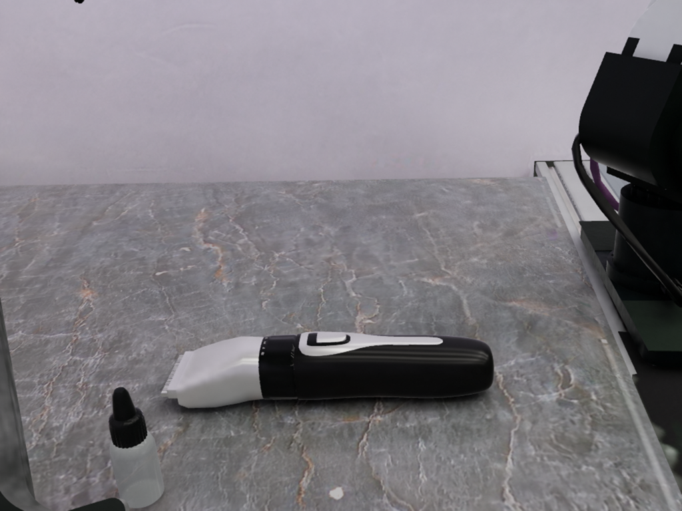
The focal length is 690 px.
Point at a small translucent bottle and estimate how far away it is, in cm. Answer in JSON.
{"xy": [143, 467], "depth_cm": 30.6}
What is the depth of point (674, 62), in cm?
38.8
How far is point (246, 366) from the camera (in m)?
0.369
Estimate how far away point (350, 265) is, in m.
0.542
